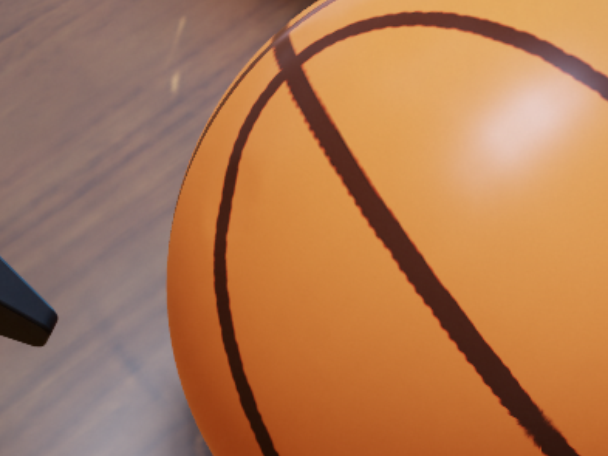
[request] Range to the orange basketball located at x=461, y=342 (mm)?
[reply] Approximately 211 millimeters.
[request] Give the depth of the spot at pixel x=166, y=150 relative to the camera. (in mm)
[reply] Approximately 350 millimeters.
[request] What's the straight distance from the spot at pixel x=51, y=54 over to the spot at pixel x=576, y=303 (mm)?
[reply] Approximately 192 millimeters.
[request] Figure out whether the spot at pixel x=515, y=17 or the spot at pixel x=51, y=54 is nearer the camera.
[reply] The spot at pixel x=515, y=17.
